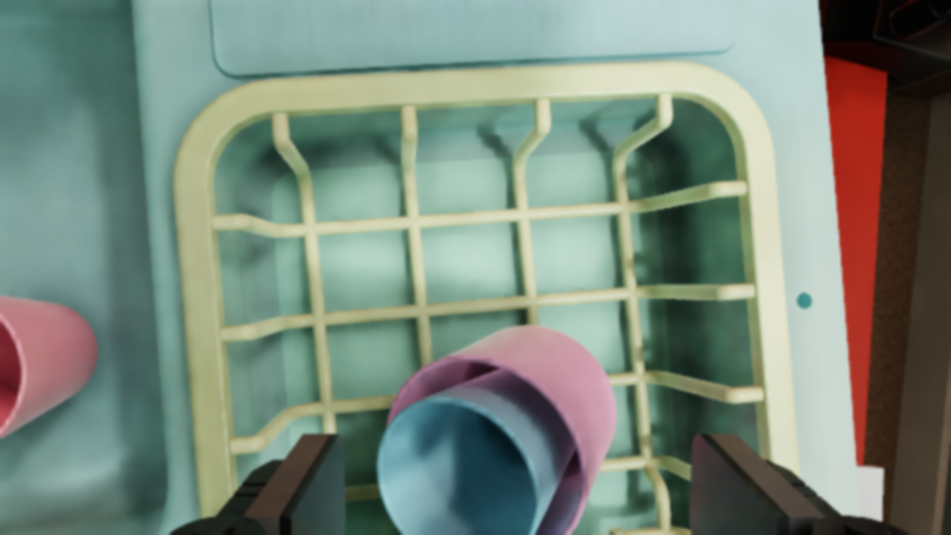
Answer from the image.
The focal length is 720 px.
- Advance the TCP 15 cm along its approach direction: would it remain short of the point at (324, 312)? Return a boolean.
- False
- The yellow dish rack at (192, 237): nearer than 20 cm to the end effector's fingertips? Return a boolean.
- True
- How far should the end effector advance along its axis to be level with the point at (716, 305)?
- Approximately 7.1 cm
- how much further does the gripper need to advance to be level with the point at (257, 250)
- Approximately 7.3 cm
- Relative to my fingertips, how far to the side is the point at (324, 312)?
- Left: 5.0 cm
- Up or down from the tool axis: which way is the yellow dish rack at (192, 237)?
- Up
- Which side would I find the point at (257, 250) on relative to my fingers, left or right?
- Left
